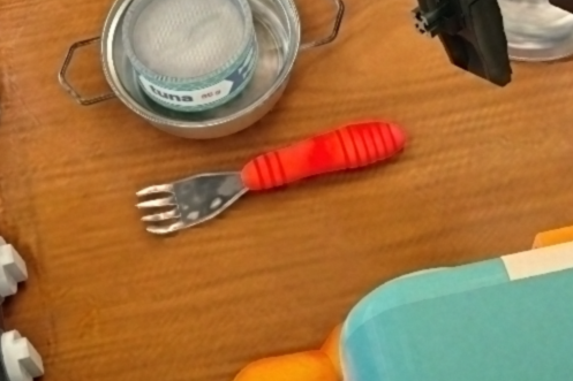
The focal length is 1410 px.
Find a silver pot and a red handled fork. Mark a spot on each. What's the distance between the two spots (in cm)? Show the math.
Silver pot: pixel (266, 85), depth ~ 71.7 cm
Red handled fork: pixel (310, 155), depth ~ 67.8 cm
Difference in the image plane ~ 4.0 cm
Depth difference = 71.7 - 67.8 = 3.9 cm
Straight-line distance = sqrt(difference in the image plane**2 + depth difference**2) = sqrt(4.0**2 + 3.9**2) = 5.6 cm
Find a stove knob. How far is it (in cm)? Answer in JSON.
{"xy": [16, 347], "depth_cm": 64.0}
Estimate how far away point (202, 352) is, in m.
0.66
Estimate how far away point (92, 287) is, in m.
0.68
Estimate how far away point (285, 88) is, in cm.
71.5
